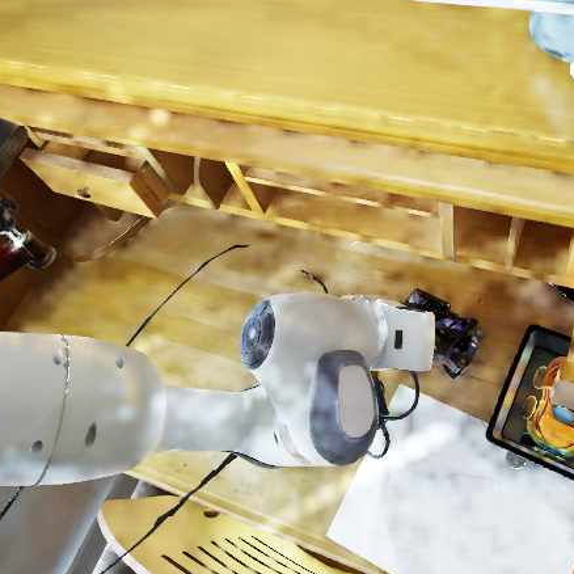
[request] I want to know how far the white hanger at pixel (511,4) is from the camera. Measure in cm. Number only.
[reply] 41.2
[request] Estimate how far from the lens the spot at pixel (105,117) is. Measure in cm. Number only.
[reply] 64.0
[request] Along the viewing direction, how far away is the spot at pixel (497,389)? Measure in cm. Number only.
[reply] 73.3
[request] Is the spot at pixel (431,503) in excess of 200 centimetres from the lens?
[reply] no
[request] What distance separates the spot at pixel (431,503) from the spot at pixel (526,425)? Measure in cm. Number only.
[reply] 15.8
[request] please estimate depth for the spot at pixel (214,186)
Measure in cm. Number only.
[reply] 79.5
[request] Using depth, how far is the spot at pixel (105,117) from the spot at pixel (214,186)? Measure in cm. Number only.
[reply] 19.0
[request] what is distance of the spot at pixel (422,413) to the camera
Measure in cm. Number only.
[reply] 74.8
